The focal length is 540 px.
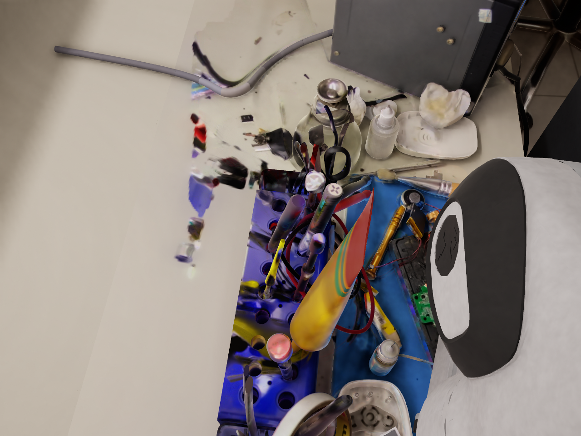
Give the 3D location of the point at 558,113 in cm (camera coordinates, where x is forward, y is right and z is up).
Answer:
(79.5, 39.5, 15.4)

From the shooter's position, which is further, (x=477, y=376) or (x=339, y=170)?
(x=339, y=170)

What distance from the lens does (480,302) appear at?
0.238 metres

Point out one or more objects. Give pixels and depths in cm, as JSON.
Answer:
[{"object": "crumpled tissue", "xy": [439, 106], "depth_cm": 65.1}, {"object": "large yellow glue tube", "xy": [331, 288], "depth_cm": 34.1}]

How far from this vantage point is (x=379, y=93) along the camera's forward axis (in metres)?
0.706

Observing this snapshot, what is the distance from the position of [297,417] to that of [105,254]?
30.4 centimetres

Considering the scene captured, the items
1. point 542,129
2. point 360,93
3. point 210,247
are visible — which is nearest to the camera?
point 210,247

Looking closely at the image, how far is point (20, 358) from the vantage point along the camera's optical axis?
536mm

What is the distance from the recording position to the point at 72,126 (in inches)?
26.65

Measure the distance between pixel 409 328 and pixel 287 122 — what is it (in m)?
0.296

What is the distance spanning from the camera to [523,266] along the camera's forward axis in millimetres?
231

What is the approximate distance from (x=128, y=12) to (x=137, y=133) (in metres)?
0.222

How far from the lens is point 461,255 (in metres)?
0.254

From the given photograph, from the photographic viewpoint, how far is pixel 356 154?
0.624 metres

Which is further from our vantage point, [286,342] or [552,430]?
[286,342]

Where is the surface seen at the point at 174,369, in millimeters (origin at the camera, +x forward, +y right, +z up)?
(531, -115, -149)

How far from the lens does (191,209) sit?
61.9 centimetres

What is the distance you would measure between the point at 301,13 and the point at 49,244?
46.7cm
